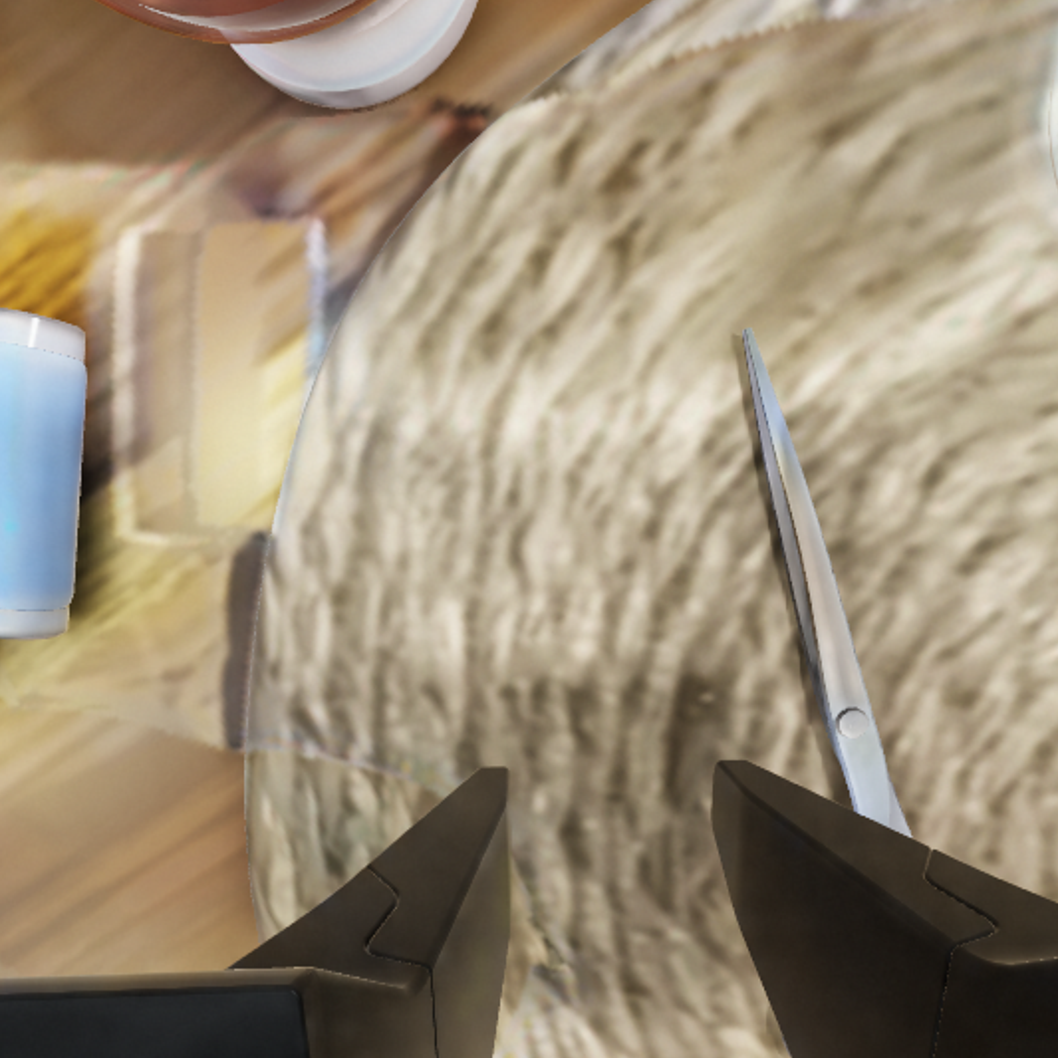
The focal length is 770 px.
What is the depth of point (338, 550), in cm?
13.8
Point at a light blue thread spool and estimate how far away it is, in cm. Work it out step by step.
Location: (8, 429)
Opposite edges: (12, 638), (31, 313)
Size in pixels = √((31 - 12)² + (638 - 313)²) = 326 px
Physical size ≈ 5.5 cm
Distance = focal length × physical size / size in pixels = 770 × 5.5 / 326 = 13.0 cm
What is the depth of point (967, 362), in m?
0.126
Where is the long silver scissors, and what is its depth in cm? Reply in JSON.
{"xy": [840, 660], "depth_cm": 13.0}
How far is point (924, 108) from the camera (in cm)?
12.1
